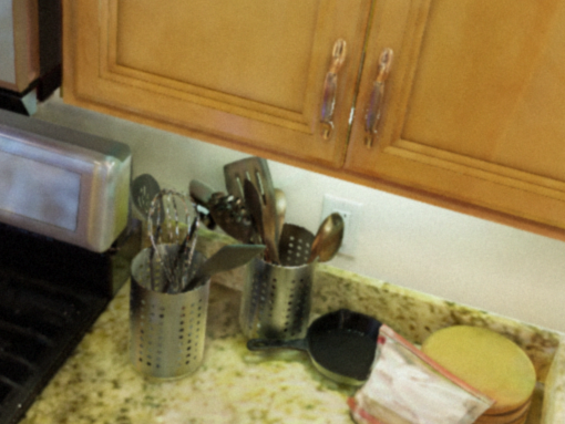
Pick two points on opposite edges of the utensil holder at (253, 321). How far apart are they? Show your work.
Actual size ~ 19.5 cm
Edge pixels: (273, 338), (288, 222)
Apparent size = sqrt((288 - 273)**2 + (338 - 222)**2) = 117 px
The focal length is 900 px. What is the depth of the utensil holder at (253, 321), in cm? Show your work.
Distance = focal length * actual size / apparent size = 900 * 19.5 / 117 = 150.0 cm
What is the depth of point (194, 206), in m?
1.393
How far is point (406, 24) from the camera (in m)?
0.956
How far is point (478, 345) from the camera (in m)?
1.467
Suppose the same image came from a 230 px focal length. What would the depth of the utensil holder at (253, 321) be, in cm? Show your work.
Distance = focal length * actual size / apparent size = 230 * 19.5 / 117 = 38.3 cm
